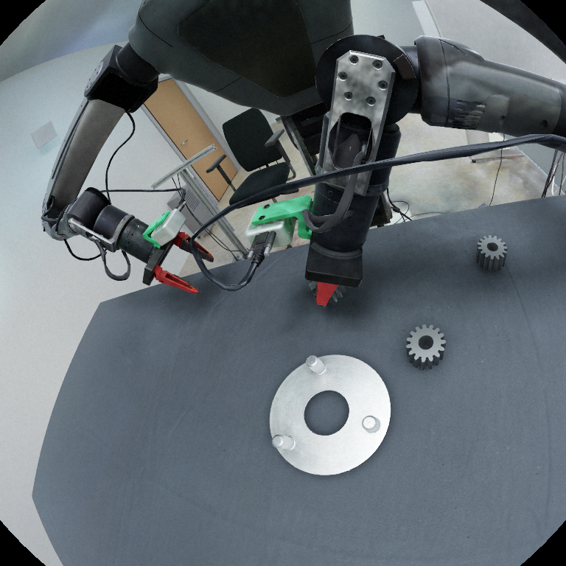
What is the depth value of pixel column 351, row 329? The camera is 30.2 centimetres from pixel column 351, row 329.
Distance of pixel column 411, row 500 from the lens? Around 14.9 centimetres.
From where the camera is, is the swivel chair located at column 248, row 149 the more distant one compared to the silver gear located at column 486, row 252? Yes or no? yes
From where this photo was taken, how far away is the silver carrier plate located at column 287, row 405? Estimated at 26.8 centimetres.
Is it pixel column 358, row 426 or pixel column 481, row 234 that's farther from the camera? Pixel column 481, row 234 is deeper.
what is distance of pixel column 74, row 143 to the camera It's roughly 31.5 centimetres from the lens.
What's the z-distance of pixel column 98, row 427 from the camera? That's 40.6 centimetres.
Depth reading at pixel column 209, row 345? I'd estimate 40.3 centimetres.
